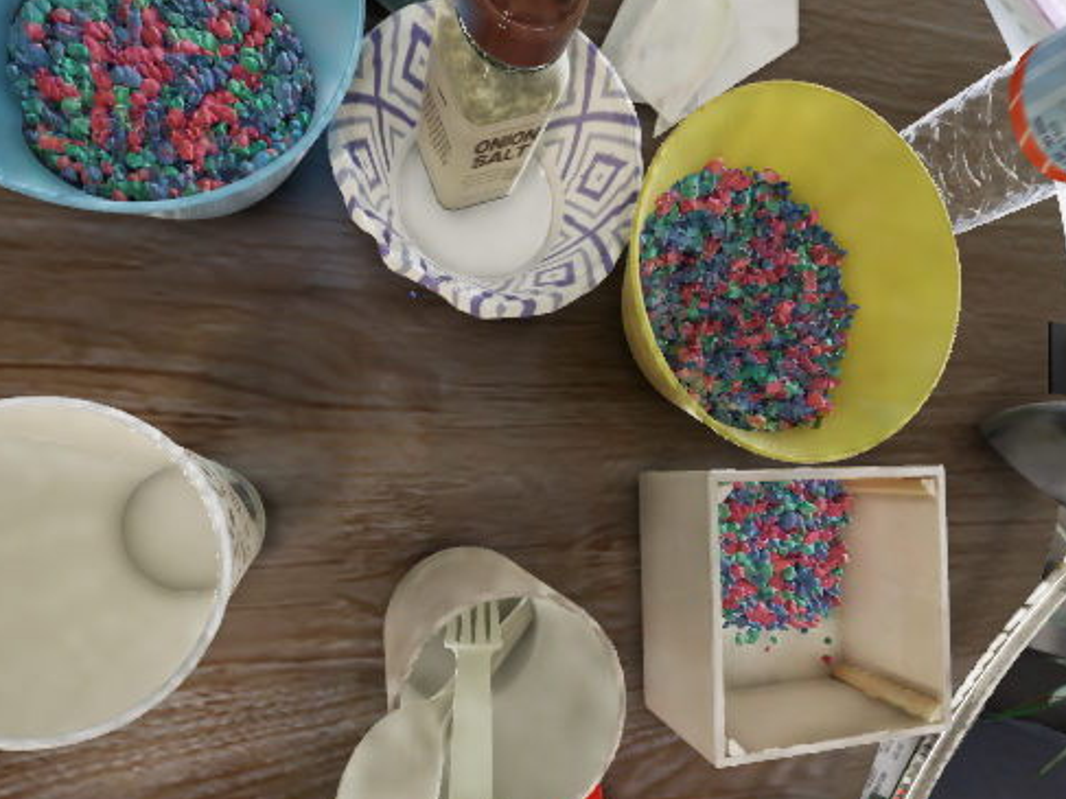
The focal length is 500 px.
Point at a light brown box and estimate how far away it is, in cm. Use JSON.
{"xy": [859, 635], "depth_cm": 28.9}
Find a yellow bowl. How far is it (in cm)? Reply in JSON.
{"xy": [784, 360], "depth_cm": 26.8}
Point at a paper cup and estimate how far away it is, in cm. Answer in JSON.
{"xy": [14, 631], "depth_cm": 15.6}
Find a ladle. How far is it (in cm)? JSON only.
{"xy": [1062, 452], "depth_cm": 27.5}
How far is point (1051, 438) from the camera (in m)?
0.279
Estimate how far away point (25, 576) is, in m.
0.170
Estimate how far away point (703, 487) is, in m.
0.225
